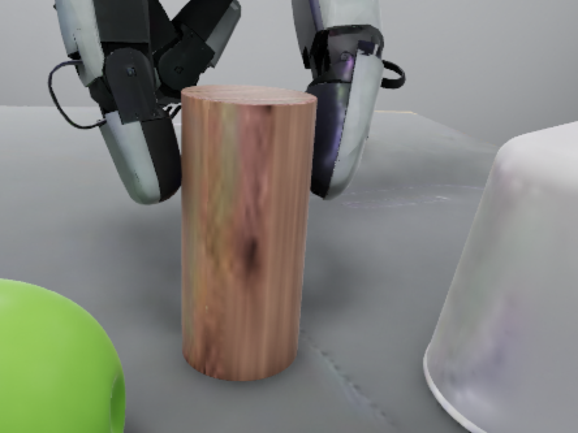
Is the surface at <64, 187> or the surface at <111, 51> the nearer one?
surface at <111, 51>
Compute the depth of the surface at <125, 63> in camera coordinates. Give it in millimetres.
181
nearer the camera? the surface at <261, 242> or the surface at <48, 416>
surface at <48, 416>
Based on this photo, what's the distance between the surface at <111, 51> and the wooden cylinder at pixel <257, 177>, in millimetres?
61
